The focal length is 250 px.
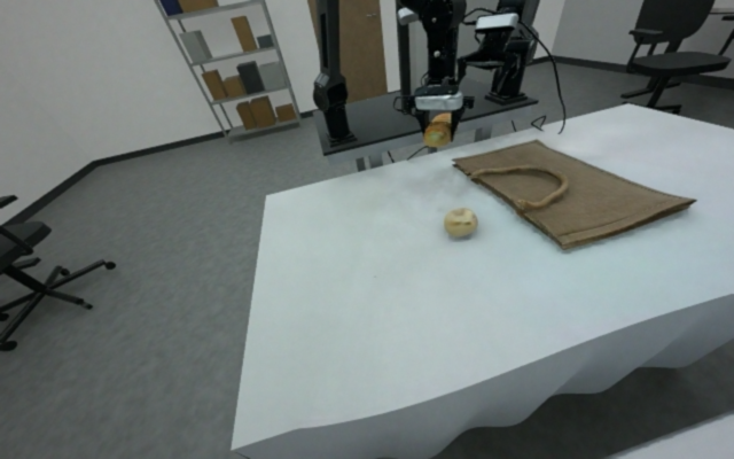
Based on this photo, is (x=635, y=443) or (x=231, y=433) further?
(x=231, y=433)

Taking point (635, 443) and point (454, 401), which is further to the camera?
point (635, 443)

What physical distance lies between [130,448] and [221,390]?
1.153 feet

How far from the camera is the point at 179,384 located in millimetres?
1146

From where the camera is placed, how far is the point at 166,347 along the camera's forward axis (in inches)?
51.19

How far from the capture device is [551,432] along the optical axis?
2.767 feet

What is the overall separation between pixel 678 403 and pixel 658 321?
87.7 cm

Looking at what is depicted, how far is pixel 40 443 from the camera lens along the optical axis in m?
1.05

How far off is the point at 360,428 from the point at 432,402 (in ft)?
0.36

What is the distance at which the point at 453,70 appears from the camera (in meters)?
0.51

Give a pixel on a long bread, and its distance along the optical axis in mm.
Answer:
(438,133), 569 mm

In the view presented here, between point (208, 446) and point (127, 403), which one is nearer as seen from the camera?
point (208, 446)

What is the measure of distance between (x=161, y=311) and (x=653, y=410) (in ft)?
7.37

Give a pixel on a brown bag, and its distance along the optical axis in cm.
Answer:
[561,179], 58.9 cm

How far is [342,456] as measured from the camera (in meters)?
0.40

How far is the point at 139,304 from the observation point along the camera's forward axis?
5.077 ft

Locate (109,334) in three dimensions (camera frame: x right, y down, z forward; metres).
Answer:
(-1.432, 0.584, 1.414)

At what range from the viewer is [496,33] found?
0.62 m

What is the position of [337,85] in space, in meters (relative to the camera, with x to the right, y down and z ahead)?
(-0.085, -0.420, 0.742)
